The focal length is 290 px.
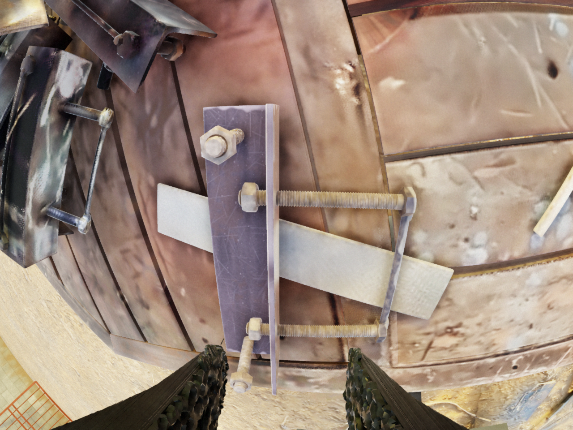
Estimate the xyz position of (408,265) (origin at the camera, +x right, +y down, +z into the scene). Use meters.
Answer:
(0.067, 0.028, 0.149)

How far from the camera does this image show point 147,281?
0.23 meters

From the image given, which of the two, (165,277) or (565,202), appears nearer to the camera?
(565,202)

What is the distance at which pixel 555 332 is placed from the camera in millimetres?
133

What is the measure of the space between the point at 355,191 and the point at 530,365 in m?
0.19

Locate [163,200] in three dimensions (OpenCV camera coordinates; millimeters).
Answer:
(-82, -9, 184)

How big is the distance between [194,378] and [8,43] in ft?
0.88

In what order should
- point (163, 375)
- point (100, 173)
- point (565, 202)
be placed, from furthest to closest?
point (163, 375)
point (100, 173)
point (565, 202)

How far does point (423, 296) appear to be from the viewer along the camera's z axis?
15.2 cm

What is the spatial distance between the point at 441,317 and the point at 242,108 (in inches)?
6.57

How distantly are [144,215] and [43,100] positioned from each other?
0.378ft

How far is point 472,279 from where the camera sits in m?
0.14

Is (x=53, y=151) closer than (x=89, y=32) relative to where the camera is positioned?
No

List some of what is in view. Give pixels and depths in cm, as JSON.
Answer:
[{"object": "long thin cream rod", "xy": [558, 205], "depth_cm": 11.1}, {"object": "loose steel bracket", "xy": [125, 28], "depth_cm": 11.2}, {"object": "metal angle bracket", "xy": [231, 169], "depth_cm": 15.1}]

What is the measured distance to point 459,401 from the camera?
0.96m

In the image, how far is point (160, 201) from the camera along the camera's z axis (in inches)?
7.29

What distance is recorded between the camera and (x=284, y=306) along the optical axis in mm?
191

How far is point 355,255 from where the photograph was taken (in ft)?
0.51
